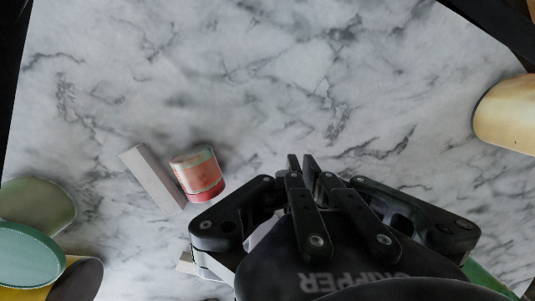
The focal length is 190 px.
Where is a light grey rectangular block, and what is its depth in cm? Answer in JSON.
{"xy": [160, 186], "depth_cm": 22.7}
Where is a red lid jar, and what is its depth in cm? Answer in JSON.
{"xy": [198, 175], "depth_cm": 19.4}
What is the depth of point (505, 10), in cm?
3.1
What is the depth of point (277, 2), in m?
0.180
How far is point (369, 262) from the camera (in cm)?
6.9
